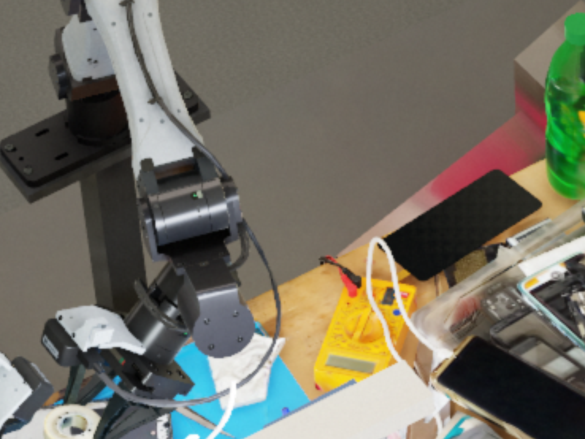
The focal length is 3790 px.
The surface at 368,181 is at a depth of sixteen feet.
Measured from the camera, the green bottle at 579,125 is twelve feet away.
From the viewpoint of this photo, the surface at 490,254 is twelve feet away.
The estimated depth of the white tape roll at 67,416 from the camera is eleven feet.
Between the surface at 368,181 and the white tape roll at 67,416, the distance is five feet.
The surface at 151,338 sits eleven feet from the camera.
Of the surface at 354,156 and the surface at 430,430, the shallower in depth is the surface at 430,430.
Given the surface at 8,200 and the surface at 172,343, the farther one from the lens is the surface at 8,200.
